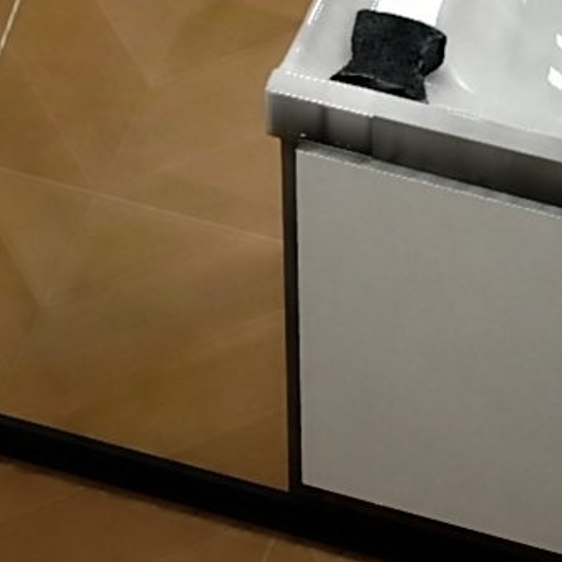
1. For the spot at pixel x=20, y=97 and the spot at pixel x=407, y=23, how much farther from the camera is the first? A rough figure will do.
The spot at pixel x=20, y=97 is 1.0 meters farther back.
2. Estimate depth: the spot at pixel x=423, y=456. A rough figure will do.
Somewhere near 4.8 meters.
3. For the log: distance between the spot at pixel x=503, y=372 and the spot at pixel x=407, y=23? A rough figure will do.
That's roughly 0.4 meters.
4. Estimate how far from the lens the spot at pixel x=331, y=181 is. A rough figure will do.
Roughly 4.5 meters from the viewpoint.
